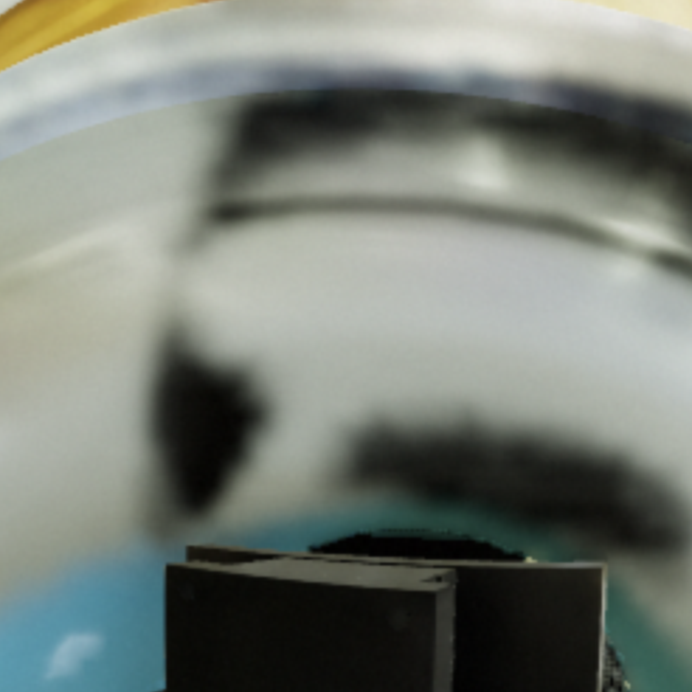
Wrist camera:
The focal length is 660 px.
1. At what distance from the camera does point (x=684, y=428) appear (cm)?
10.7 cm
2. Could you estimate how far point (x=603, y=71) is from the camera (cm)?
4.0 cm
3. In three-dimensional space, how far apart are point (x=82, y=580) and point (x=684, y=428) (cm)?
14.9 cm
